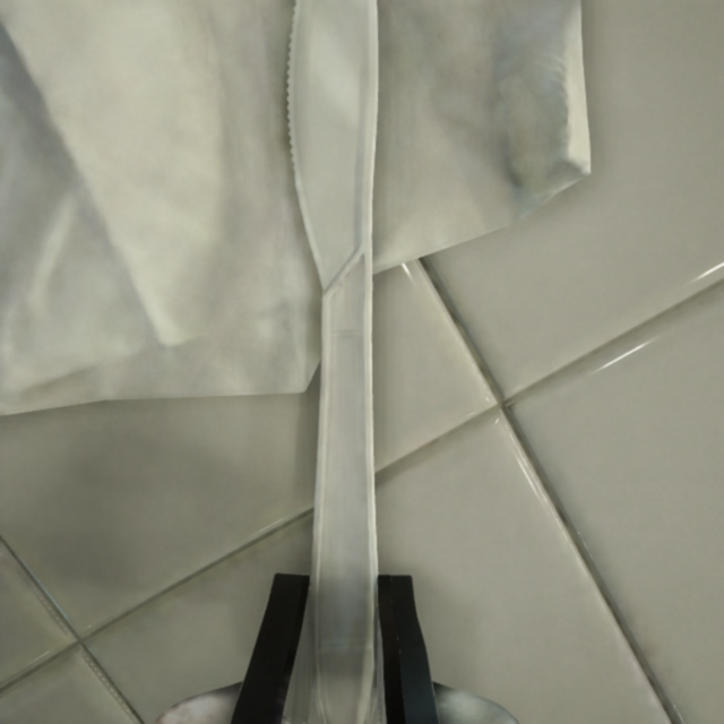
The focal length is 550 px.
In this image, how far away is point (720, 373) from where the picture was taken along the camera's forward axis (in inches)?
4.61

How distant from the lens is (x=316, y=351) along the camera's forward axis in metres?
0.11

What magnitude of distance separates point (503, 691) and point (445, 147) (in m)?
0.12

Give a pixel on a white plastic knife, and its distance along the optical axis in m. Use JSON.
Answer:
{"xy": [338, 592], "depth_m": 0.105}

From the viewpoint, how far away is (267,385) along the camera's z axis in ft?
0.37

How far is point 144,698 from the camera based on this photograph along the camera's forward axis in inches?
5.07

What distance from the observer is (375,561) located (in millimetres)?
103

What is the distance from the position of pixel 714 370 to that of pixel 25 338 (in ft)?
0.46

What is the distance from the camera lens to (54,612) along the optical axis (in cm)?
12.6

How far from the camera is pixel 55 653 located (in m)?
0.13

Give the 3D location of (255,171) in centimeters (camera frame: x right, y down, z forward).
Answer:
(-2.0, -3.6, 10.3)

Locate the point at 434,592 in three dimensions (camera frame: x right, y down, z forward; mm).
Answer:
(17, 53, 125)

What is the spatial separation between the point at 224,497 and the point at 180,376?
0.03 meters

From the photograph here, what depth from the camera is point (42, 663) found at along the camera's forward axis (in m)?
0.13

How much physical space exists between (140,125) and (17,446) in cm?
7.2

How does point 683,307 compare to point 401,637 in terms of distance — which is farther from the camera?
point 683,307

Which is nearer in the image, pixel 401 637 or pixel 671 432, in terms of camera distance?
pixel 401 637
